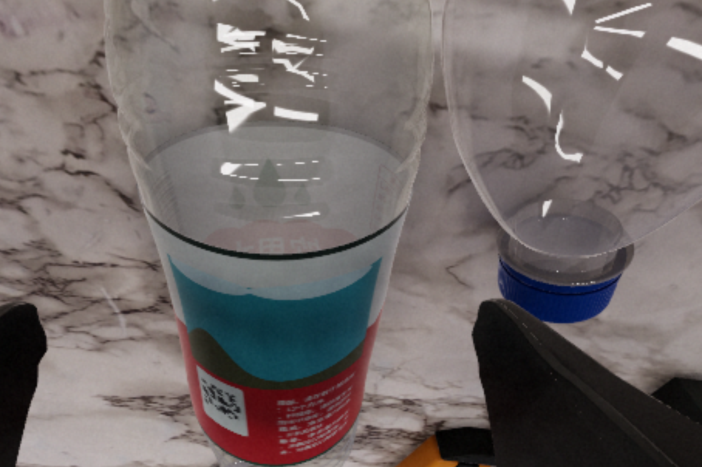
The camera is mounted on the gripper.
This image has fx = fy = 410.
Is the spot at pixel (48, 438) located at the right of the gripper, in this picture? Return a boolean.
false
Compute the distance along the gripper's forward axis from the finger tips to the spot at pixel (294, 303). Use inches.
The spot at pixel (294, 303) is 0.2 in ahead.
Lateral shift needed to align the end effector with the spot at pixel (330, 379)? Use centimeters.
It's 1.5 cm to the right.
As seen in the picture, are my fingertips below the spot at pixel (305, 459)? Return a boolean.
False.
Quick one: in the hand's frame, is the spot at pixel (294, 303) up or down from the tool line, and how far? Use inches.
Shift 0.5 in up.
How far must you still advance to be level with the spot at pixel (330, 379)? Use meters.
0.020 m along the approach axis.
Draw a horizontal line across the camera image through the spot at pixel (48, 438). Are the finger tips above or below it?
The finger tips appear above the spot at pixel (48, 438) in the camera image.
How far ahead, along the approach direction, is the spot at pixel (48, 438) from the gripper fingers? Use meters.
Looks like 0.129 m.
